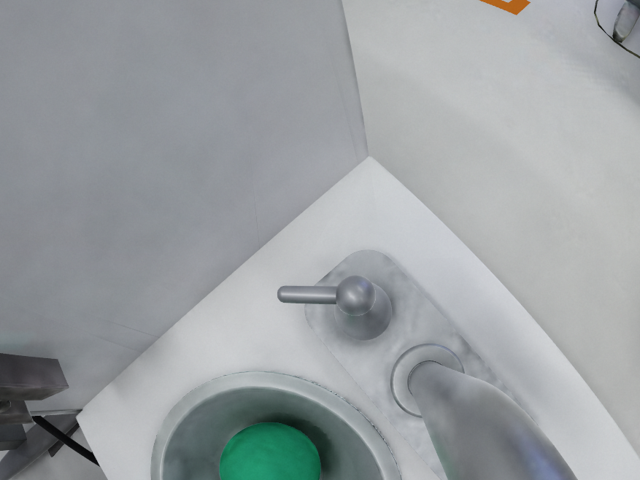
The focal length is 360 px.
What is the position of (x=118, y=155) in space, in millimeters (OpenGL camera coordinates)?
(-67, 29, -104)

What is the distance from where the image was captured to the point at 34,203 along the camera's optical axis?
0.090 metres

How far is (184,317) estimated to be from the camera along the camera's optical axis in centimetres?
21.9

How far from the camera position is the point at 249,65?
114mm

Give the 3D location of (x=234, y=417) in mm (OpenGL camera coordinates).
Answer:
(-60, -127, -228)

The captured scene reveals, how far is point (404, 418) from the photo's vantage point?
163 millimetres

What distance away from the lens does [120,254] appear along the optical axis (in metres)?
0.138

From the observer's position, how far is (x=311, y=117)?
0.160m

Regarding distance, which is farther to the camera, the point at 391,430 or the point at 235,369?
the point at 235,369

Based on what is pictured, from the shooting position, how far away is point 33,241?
9.8 centimetres

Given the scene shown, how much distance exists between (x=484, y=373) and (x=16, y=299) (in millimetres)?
221

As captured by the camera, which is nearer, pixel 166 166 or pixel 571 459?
pixel 166 166

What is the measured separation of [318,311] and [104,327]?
0.120m

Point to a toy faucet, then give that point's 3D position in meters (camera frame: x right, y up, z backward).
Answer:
(498,440), at (0.029, -0.032, -0.046)

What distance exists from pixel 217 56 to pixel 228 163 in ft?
0.170

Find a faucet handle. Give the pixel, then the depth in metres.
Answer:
(363,309), 0.136 metres

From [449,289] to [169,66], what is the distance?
0.176m

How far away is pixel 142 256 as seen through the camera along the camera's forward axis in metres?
0.150

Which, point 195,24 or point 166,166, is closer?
point 195,24

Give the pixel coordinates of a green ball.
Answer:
(262, 455)
